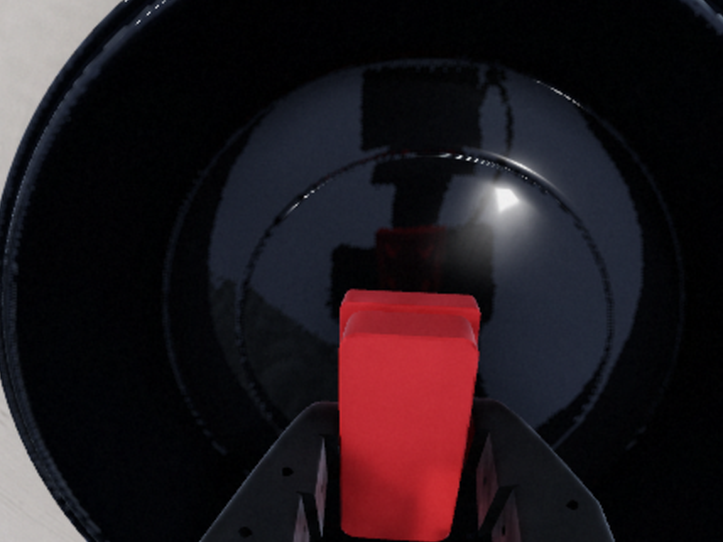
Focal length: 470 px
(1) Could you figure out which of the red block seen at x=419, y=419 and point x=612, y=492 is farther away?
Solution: point x=612, y=492
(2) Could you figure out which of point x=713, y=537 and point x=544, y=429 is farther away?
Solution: point x=544, y=429
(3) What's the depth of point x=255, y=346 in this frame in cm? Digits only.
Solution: 10.0
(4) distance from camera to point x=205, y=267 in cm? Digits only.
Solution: 9.6
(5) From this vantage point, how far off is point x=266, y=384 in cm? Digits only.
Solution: 10.3
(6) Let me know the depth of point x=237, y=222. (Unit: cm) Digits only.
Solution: 9.2
